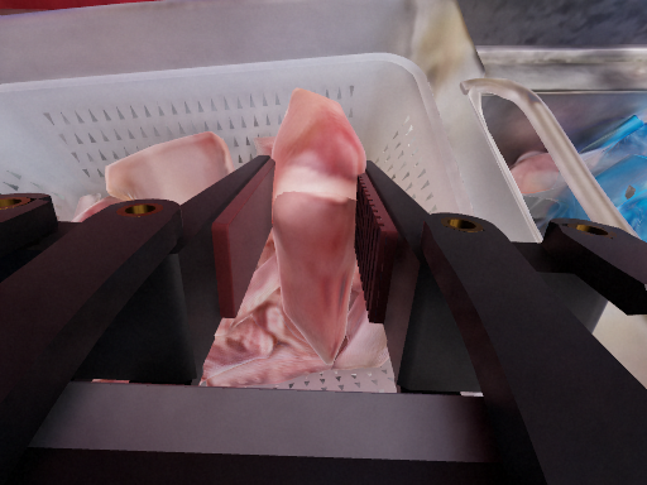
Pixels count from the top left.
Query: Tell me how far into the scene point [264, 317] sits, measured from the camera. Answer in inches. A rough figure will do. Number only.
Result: 9
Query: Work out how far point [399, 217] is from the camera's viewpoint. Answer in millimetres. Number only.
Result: 63
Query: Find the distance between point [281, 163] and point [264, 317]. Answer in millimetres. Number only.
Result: 137
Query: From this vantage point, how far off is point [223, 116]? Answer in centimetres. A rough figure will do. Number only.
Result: 26
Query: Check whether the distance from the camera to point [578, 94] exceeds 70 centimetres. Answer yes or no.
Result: no
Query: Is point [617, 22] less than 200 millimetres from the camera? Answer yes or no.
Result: no
